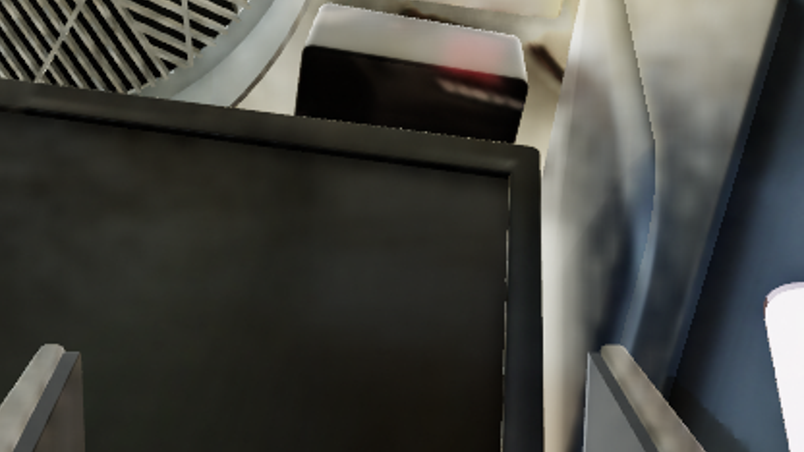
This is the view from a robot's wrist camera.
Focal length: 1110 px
Quick one: gripper-relative move to pixel (717, 196), all three components, in centimeters? -> 7.5 cm to the right; 3.5 cm up; 2.4 cm forward.
